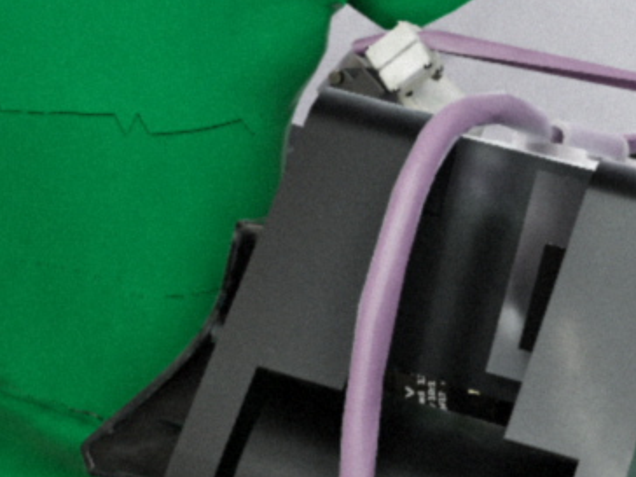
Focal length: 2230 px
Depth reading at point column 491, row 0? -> Depth: 114.4 centimetres.
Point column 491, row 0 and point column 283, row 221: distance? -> 68.3 centimetres
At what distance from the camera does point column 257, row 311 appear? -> It's 47.0 centimetres away.
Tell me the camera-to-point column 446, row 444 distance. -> Around 45.9 centimetres.
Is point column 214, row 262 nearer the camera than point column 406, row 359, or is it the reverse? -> The nearer one is point column 406, row 359.
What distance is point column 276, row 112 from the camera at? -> Looks like 78.8 centimetres.
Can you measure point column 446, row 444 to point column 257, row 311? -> Around 4.9 centimetres, point to point.
